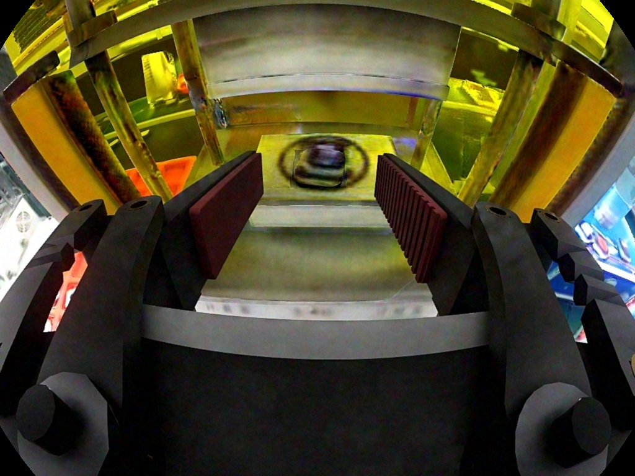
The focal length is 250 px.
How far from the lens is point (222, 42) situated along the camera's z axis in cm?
10.0

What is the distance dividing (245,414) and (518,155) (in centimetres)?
14.7

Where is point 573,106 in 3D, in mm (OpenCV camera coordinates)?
(102, -52, 54)

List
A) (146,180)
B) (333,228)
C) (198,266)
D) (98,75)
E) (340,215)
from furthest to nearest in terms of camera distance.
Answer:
(333,228), (340,215), (146,180), (98,75), (198,266)

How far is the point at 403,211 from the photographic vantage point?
80mm

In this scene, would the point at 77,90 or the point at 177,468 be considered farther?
the point at 77,90

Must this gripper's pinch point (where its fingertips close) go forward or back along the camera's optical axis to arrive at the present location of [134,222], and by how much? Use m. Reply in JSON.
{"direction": "back", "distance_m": 0.085}

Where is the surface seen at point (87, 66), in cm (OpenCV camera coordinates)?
(-13.4, -10.0, 8.0)

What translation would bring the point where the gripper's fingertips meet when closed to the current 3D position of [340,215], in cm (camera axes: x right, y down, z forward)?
(1.9, 1.3, 9.7)

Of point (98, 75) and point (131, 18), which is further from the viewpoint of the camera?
point (98, 75)

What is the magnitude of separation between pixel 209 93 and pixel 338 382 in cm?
15.7

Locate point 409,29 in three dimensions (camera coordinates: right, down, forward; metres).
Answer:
(0.047, -0.106, 0.093)

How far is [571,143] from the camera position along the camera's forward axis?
67 mm

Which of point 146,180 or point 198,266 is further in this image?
point 146,180

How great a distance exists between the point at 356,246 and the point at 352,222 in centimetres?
2.6

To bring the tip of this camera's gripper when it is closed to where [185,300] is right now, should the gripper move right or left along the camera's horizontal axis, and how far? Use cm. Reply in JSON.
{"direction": "left", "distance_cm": 3.2}

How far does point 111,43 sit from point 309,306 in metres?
0.23

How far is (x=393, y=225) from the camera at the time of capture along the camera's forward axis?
91mm

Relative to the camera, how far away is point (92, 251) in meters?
0.04

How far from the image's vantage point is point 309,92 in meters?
0.30

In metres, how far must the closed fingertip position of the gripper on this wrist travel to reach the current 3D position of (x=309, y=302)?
0.13

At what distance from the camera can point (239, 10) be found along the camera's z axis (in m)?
0.09

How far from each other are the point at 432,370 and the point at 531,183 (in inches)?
4.82

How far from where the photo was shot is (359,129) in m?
0.34

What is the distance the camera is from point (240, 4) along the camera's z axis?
0.228 ft

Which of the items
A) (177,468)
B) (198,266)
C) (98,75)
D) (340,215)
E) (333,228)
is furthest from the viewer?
(333,228)
